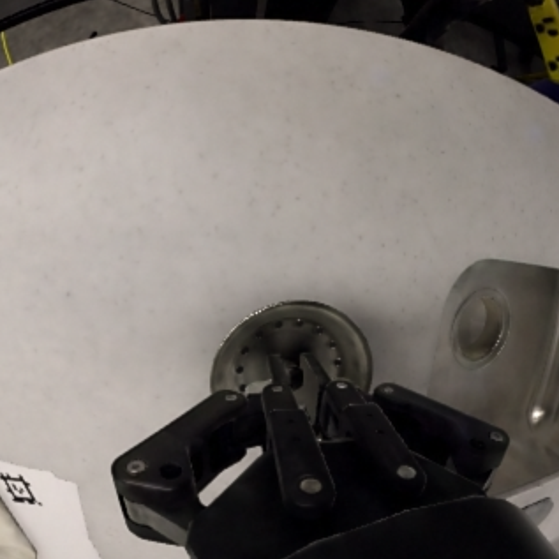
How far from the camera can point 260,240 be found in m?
0.20

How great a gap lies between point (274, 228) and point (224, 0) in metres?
0.96

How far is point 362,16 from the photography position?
0.97 meters

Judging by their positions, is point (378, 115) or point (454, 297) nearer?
point (378, 115)

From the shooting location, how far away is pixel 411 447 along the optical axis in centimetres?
11.8

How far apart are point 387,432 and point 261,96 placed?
18.3 centimetres

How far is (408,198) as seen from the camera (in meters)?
0.20

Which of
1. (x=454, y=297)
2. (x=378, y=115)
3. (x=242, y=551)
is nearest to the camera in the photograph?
(x=242, y=551)

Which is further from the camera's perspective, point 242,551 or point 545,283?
point 545,283

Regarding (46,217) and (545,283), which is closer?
(46,217)

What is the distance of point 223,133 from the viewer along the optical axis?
18.2 centimetres

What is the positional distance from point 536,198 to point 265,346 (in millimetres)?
250

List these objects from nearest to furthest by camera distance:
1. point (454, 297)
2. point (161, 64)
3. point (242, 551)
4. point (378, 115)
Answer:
point (242, 551), point (161, 64), point (378, 115), point (454, 297)

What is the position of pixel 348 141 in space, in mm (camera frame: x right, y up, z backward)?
(44, 84, -192)

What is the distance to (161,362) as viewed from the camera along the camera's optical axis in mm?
198

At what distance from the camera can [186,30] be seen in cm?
16.7

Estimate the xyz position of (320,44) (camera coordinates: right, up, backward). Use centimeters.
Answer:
(3.2, 15.0, -18.0)

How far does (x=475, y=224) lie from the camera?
0.697 ft

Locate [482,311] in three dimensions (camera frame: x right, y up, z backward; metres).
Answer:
(0.307, -0.033, -0.445)

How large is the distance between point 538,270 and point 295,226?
1.411 ft

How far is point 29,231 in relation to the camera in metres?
0.17

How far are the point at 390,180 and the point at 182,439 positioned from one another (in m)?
0.18

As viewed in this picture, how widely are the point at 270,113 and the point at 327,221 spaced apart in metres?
0.07
